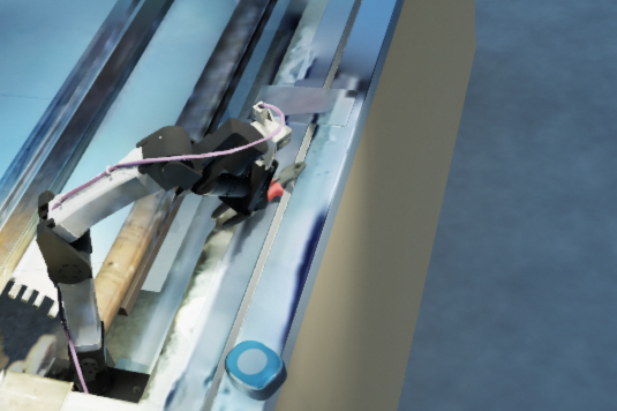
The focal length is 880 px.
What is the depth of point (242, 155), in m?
1.276
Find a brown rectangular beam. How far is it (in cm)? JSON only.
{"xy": [17, 239], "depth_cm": 208.0}
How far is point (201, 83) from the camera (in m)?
2.245
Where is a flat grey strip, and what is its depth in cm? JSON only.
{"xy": [314, 102], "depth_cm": 168.4}
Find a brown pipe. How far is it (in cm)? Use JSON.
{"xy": [236, 35], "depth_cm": 236.9}
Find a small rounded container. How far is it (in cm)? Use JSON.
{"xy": [261, 361], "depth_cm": 125.0}
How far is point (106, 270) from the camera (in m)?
1.866
